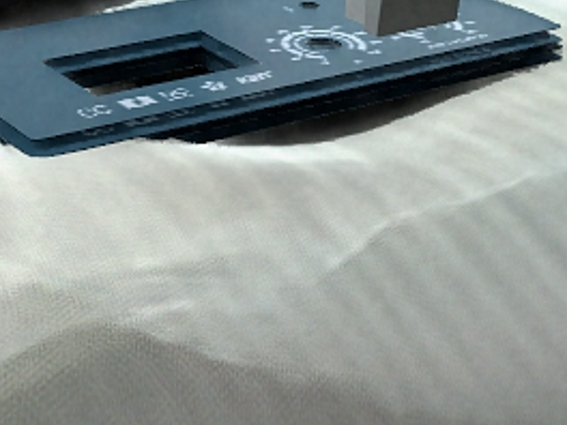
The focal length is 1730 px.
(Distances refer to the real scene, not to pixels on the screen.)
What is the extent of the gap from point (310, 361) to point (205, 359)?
0.85 inches

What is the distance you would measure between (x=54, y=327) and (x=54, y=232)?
0.084ft

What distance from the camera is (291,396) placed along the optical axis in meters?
0.314

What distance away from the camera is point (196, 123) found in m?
0.369

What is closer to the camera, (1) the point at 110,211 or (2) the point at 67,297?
(2) the point at 67,297

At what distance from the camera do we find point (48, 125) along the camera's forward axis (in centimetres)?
35.9

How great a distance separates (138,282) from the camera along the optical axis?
31.8 centimetres

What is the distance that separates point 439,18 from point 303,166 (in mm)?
45

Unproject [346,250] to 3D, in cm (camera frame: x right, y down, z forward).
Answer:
(1.3, 0.7, 34.5)

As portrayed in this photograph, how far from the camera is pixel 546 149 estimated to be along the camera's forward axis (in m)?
0.384

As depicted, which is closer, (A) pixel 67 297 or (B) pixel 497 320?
(A) pixel 67 297

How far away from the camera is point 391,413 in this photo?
1.058 ft

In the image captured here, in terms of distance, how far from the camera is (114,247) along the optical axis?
1.063 feet

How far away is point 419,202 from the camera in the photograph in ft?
1.190

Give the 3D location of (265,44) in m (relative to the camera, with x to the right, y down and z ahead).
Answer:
(-0.004, -0.040, 0.410)

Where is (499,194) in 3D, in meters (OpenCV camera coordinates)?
(0.046, -0.004, 0.368)

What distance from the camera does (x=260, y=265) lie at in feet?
1.096

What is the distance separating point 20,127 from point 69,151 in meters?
0.013

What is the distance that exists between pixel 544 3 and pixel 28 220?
0.629ft
